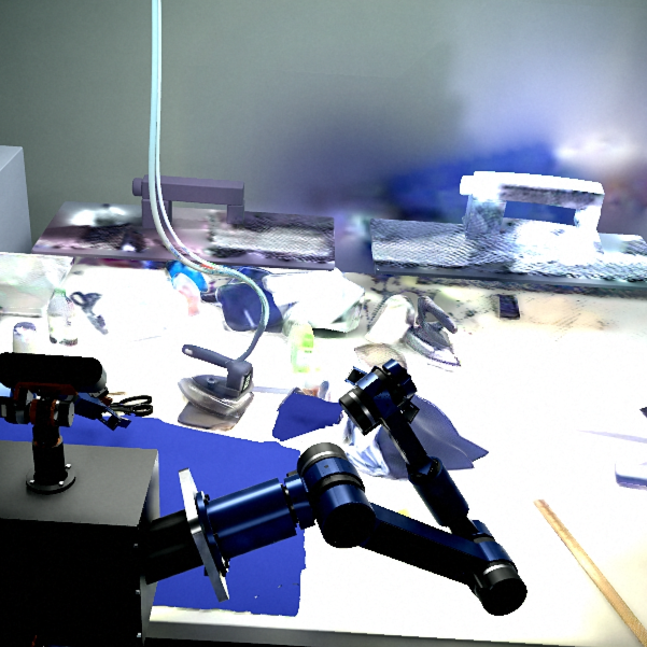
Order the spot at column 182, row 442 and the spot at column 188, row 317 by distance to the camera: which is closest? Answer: spot at column 182, row 442
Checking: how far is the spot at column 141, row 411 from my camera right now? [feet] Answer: 7.5
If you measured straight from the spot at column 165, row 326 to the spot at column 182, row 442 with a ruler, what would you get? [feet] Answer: 1.9
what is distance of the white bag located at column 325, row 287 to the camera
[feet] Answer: 9.2
